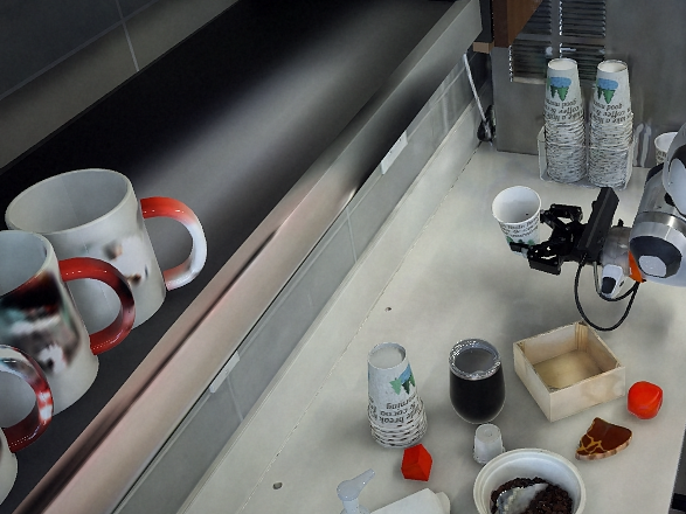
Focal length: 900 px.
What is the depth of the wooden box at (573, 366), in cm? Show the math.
Actual size ≈ 15.3 cm
Edges: (524, 385), (613, 352)
Size in the image = √((613 − 524)² + (385 − 352)²) = 95 px
Depth = focal length × actual size ÷ size in the image = 900 × 15.3 ÷ 95 = 144.9 cm
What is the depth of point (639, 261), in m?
1.475
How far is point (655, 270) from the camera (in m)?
1.485
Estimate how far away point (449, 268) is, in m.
1.773
